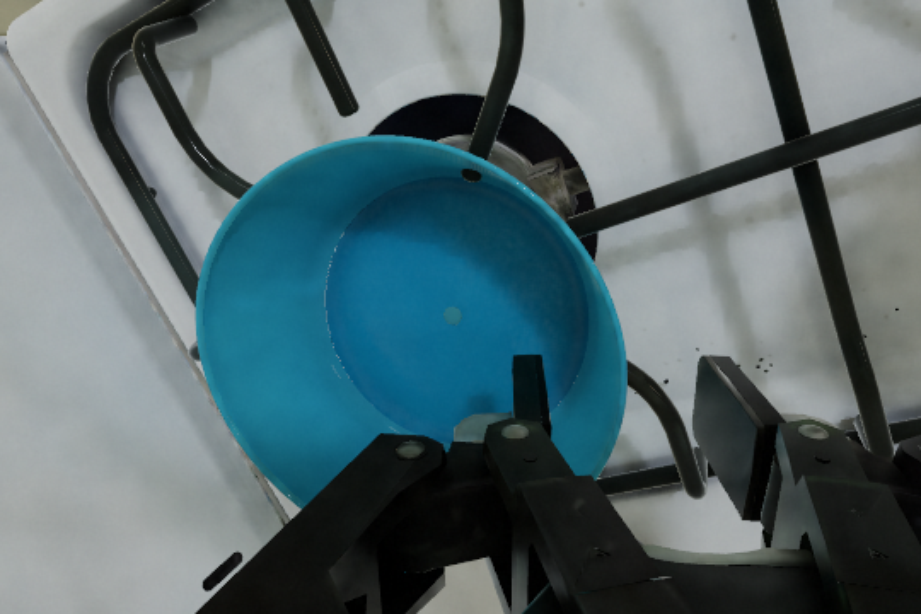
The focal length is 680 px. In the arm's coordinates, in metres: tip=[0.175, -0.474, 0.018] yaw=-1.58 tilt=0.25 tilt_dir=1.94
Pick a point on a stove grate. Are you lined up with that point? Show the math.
Stove grate: at (822, 144)
Where the gripper would land: (618, 371)
Offset right in the picture: about 0.047 m
Offset up in the picture: about 0.053 m
Picture right, in the arm's axes = (cos(yaw), sin(yaw)) = (cos(-1.58), sin(-1.58)) = (-0.009, -1.000)
Picture up, in the arm's axes = (-sin(yaw), cos(yaw)) = (1.000, -0.009)
Move = offset right * picture right + offset up * picture up = 0.047 * (-0.009, -1.000) + 0.053 * (1.000, -0.009) = (0.053, -0.047) m
Goal = tip + move = (0.175, -0.474) + (0.053, -0.047) = (0.228, -0.521) m
Length of the move = sqrt(0.053^2 + (-0.047)^2) = 0.071 m
Lined up (within 0.02 m)? 0.071 >= 0.02, so no
